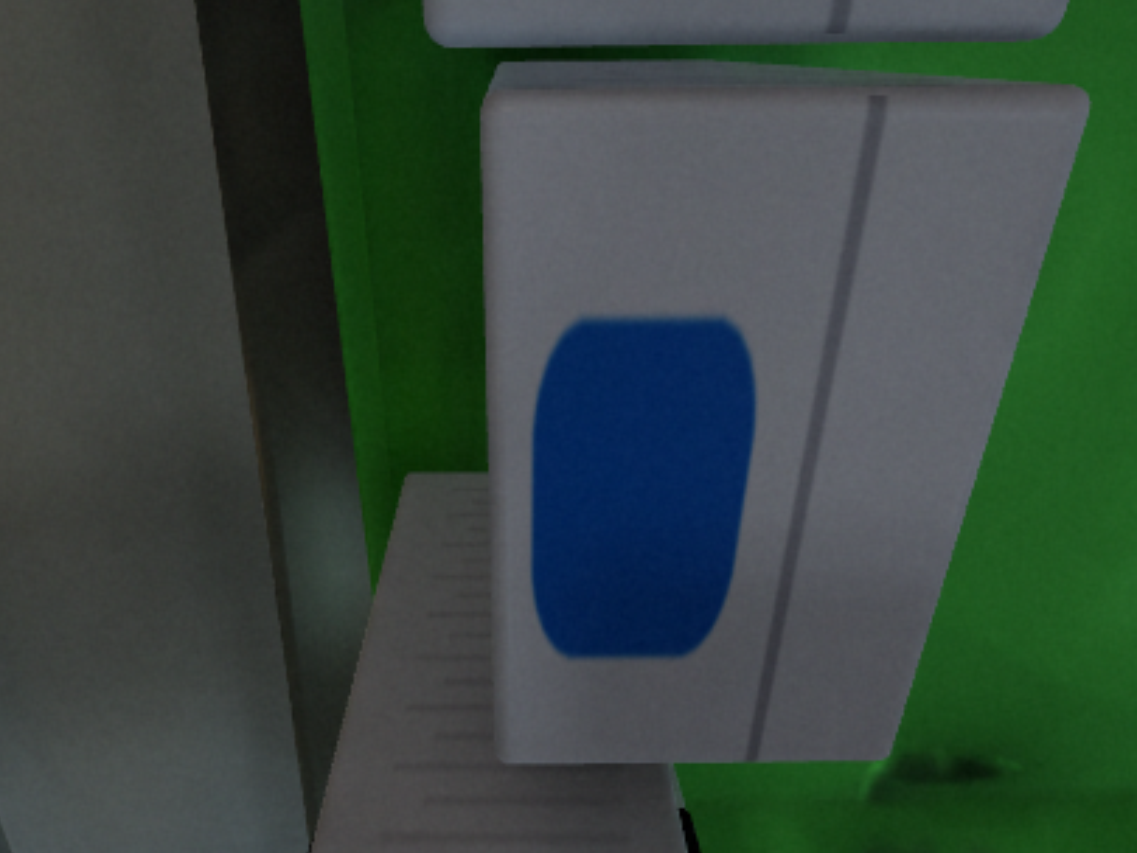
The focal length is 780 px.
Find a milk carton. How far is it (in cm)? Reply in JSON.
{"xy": [666, 439], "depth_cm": 6.1}
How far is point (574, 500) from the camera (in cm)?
6.3
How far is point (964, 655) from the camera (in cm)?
20.7
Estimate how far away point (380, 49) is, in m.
0.130
